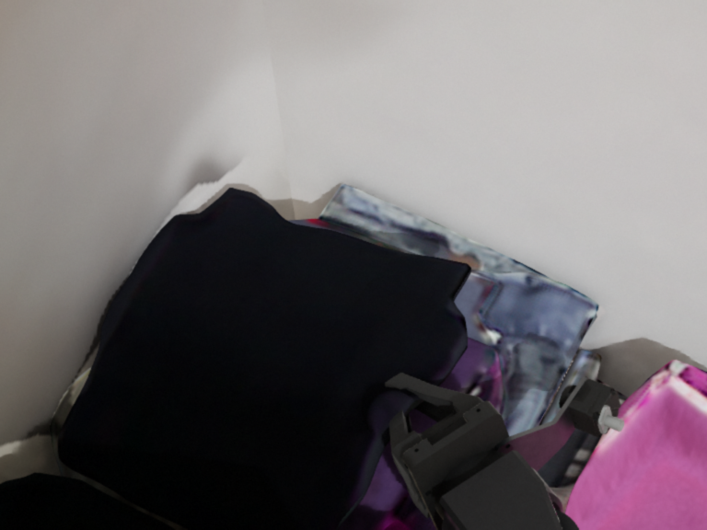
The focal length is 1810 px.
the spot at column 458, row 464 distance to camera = 1.11 m
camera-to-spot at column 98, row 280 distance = 1.31 m
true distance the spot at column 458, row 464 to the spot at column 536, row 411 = 0.18 m
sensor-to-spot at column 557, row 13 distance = 1.16 m
